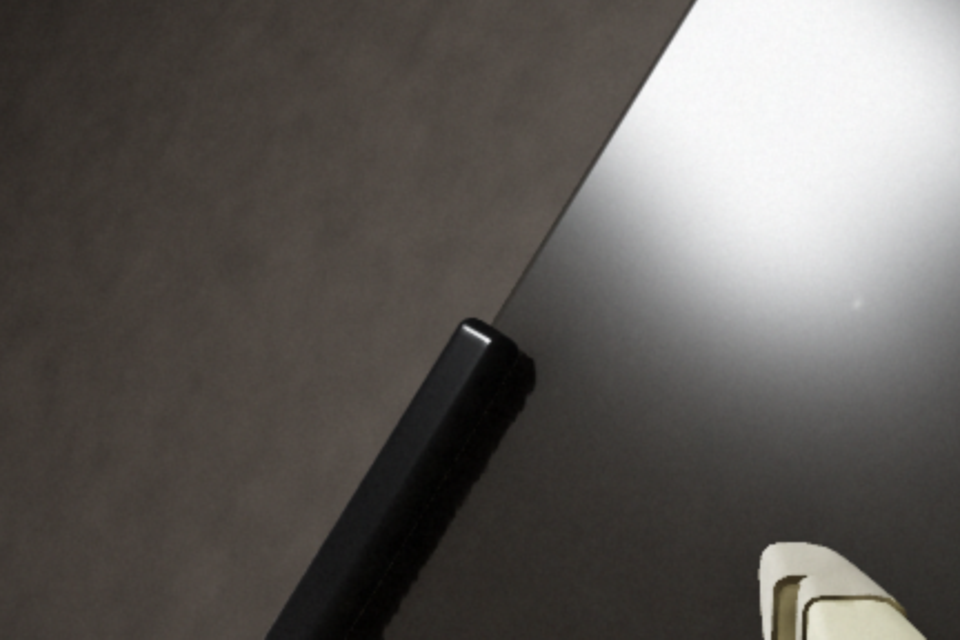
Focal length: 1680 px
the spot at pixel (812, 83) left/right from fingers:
32 mm right.
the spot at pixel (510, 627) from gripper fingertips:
89 mm.
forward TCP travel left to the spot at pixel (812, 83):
108 mm.
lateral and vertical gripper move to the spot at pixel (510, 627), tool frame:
12 mm left, then 59 mm down.
